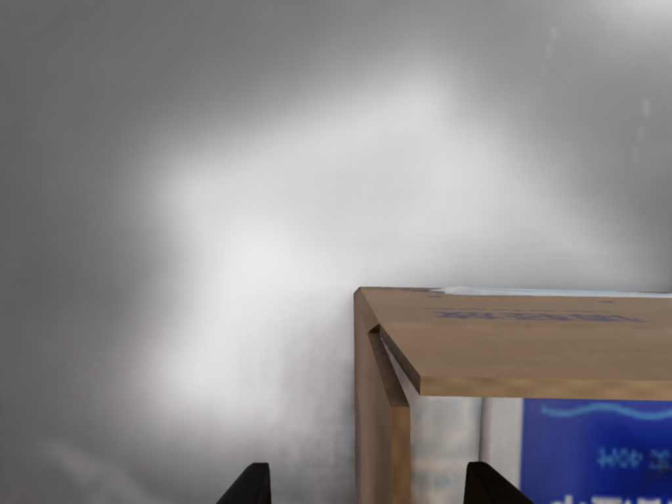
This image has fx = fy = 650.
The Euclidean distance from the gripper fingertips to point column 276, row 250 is 11.6 cm.
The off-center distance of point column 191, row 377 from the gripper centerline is 5.2 cm to the left.
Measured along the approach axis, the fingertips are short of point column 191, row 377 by 9.8 cm.
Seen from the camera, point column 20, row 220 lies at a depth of 21.2 cm.
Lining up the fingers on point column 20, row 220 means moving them 10.9 cm to the left and 0.6 cm up.
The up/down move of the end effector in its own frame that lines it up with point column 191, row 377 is 4.2 cm down.
